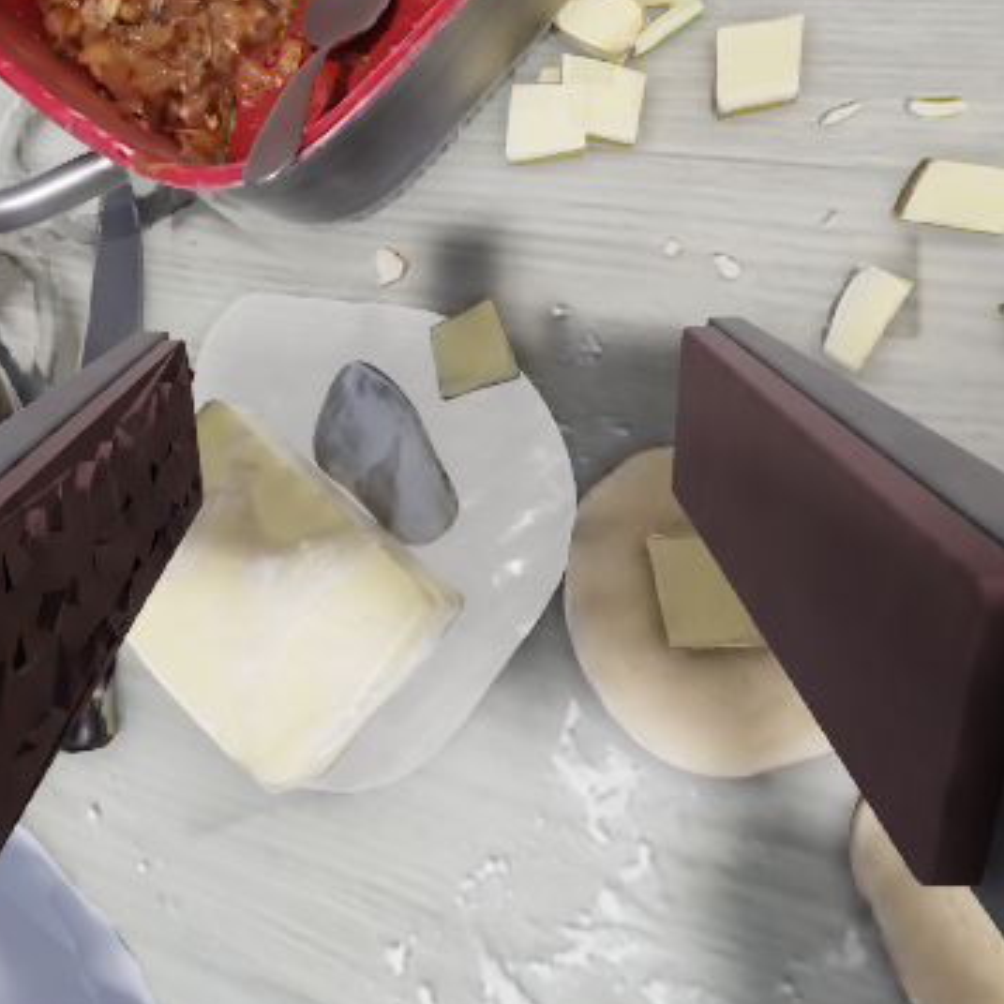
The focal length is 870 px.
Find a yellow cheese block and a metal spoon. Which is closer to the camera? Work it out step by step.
Yellow cheese block: at (392, 546), depth: about 28.9 cm
Metal spoon: at (330, 1), depth: about 36.1 cm
Depths: 28.9 < 36.1
Answer: yellow cheese block
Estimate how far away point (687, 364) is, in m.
0.091
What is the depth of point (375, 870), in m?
0.288
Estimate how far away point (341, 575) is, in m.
0.274
